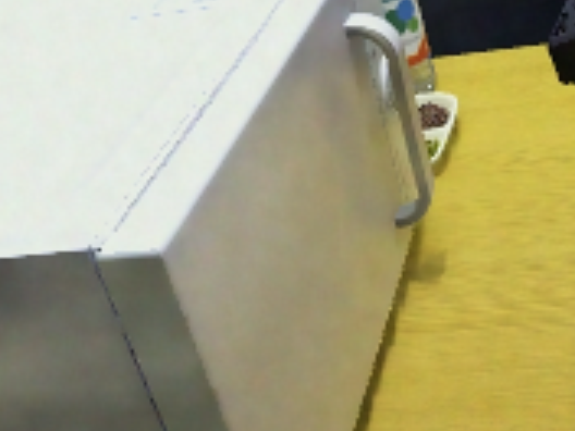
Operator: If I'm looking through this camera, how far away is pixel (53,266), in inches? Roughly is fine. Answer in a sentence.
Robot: The depth at pixel (53,266) is 19 inches.
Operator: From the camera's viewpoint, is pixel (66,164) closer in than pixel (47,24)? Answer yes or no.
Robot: yes
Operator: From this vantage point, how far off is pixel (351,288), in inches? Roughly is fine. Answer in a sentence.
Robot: In this image, the depth of pixel (351,288) is roughly 27 inches.
